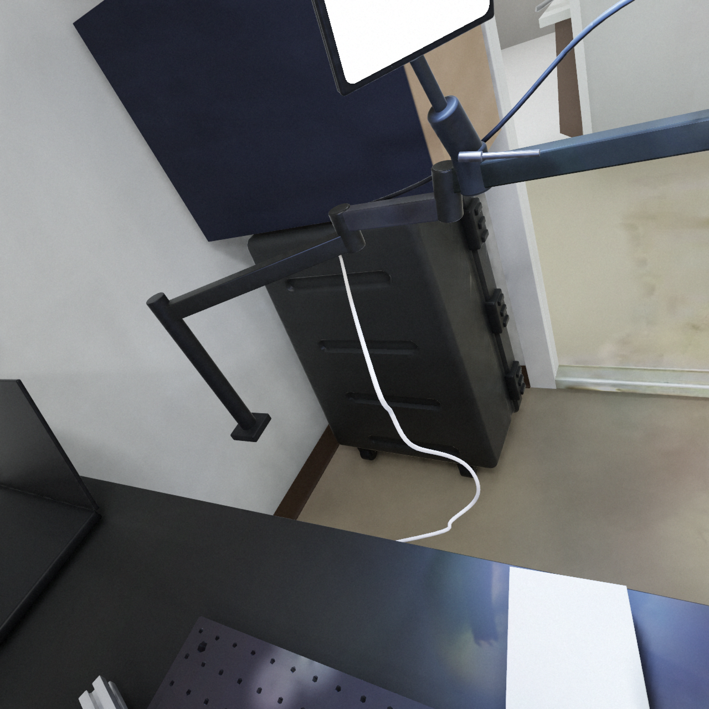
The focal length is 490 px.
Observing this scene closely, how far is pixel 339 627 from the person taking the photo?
0.48 meters

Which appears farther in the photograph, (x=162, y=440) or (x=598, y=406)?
(x=598, y=406)

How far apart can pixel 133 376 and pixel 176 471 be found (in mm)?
291

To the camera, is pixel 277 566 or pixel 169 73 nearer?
pixel 277 566

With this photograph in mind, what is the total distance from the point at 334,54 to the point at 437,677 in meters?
0.50

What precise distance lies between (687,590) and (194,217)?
1.51 m

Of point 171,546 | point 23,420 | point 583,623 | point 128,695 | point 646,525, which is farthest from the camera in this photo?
point 646,525

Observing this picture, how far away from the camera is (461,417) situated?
1.36m

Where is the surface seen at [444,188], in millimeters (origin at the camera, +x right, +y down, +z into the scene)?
(88, -163, 478)

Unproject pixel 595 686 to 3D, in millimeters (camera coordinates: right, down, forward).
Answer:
(167, 230, 338)

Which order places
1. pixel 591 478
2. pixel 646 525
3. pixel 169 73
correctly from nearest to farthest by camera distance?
pixel 169 73 < pixel 646 525 < pixel 591 478

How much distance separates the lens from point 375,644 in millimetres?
454

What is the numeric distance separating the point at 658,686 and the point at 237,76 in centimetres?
109.4

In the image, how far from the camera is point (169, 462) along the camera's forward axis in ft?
4.26

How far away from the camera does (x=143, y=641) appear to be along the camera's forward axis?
0.55 meters

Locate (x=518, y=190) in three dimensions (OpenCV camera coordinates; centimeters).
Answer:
(43.2, -43.2, 128.6)

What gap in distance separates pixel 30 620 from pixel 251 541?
0.33m

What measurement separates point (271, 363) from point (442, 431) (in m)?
0.59

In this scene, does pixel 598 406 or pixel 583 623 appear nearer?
pixel 583 623

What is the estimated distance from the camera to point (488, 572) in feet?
1.52

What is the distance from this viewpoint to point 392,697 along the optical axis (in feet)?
1.33

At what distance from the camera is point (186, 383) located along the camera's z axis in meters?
1.34

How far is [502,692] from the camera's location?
1.277 feet
